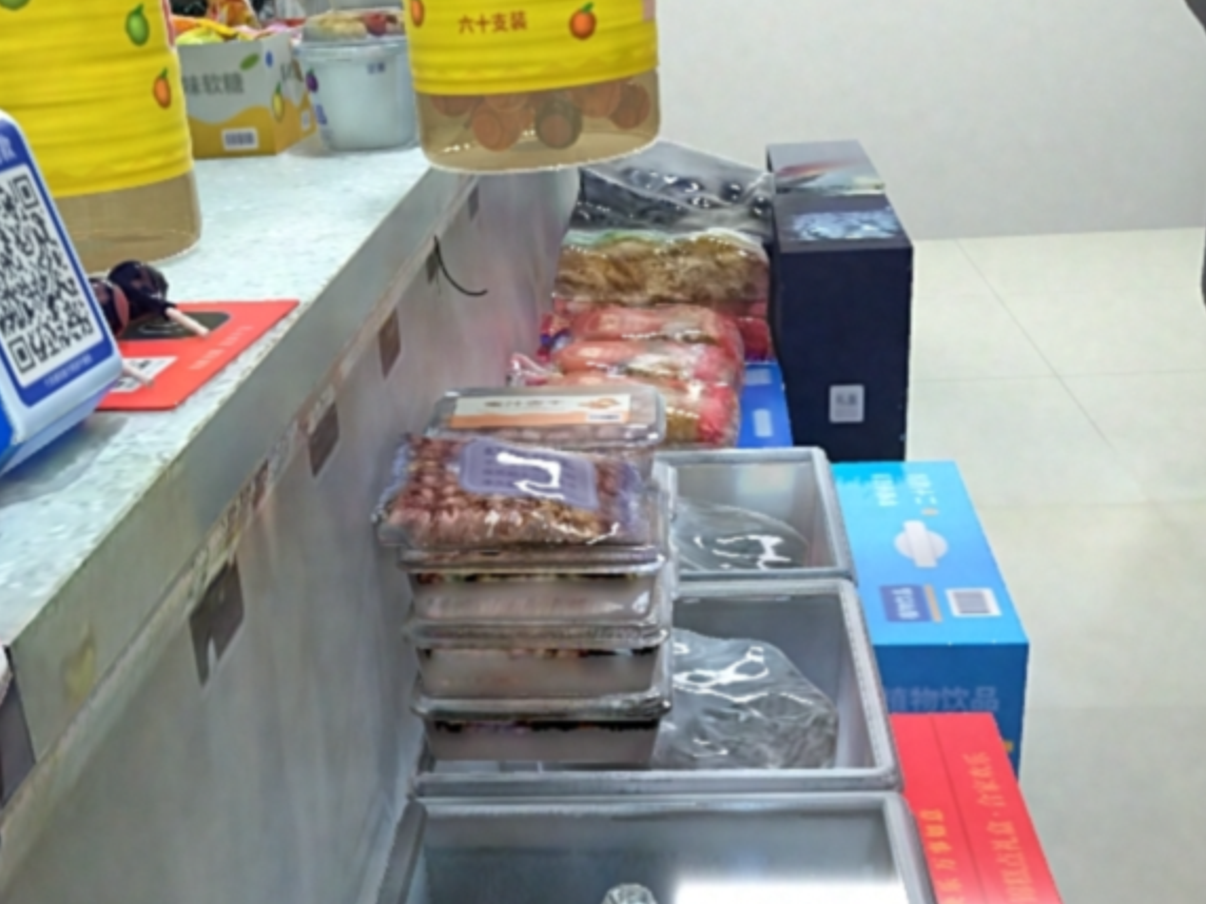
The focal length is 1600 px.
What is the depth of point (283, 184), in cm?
101.6
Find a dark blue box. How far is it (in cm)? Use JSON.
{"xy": [823, 165], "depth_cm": 224.3}
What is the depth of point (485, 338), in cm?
139.5
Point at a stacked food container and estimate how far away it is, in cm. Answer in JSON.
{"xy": [614, 723], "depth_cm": 92.5}
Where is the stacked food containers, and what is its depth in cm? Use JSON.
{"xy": [606, 580], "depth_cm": 88.6}
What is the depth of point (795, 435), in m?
1.86
